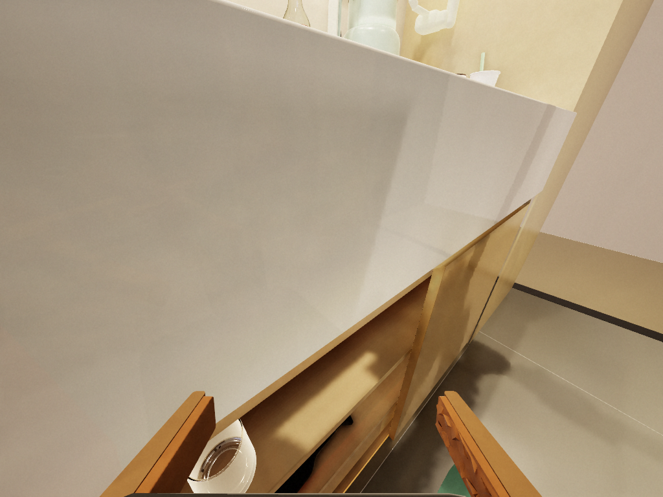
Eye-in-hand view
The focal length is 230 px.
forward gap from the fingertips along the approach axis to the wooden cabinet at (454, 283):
0.358 m
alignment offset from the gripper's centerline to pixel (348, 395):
right: 0.034 m, down: 0.261 m
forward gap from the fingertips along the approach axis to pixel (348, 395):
0.305 m
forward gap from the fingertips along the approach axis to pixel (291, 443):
0.238 m
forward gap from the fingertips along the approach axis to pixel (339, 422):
0.269 m
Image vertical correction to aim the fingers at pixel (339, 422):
down
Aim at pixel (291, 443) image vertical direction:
down
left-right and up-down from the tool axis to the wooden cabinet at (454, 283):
right: 0.242 m, down: 0.065 m
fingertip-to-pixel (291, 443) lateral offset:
left: 0.060 m
